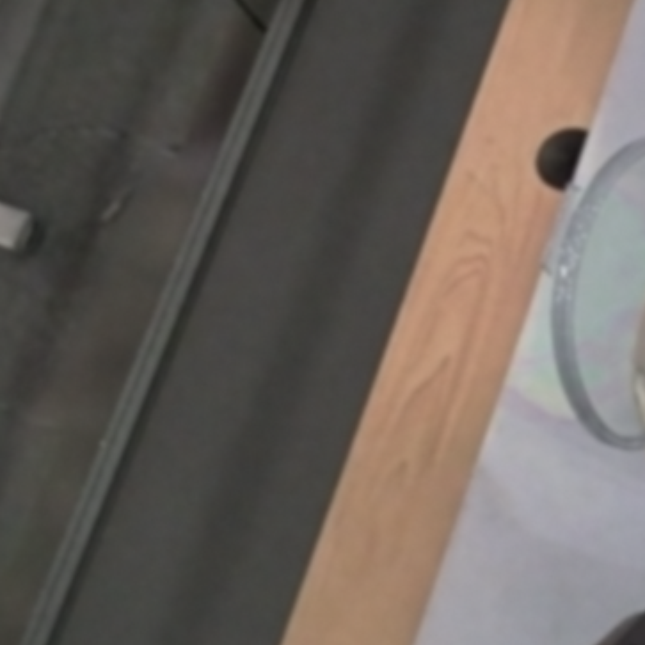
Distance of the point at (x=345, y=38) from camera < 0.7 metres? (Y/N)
N.

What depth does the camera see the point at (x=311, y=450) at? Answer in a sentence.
The point at (x=311, y=450) sits 1.56 metres from the camera.

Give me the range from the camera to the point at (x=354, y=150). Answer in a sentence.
From the viewpoint of this photo, the point at (x=354, y=150) is 1.65 metres away.

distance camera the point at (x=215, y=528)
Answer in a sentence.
The depth at the point at (x=215, y=528) is 1.58 metres.

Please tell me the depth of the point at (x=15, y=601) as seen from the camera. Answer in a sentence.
Relative to the camera, the point at (x=15, y=601) sits at a depth of 1.66 metres.

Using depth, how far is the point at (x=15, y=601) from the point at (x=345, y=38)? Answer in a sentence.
In the real scene, the point at (x=15, y=601) and the point at (x=345, y=38) are separated by 0.97 metres, point to point.

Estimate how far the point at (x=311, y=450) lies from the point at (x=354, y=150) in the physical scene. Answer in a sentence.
The 3D distance between the point at (x=354, y=150) and the point at (x=311, y=450) comes to 0.44 metres.

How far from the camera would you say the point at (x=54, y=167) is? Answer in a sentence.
The z-distance from the camera to the point at (x=54, y=167) is 1.85 metres.

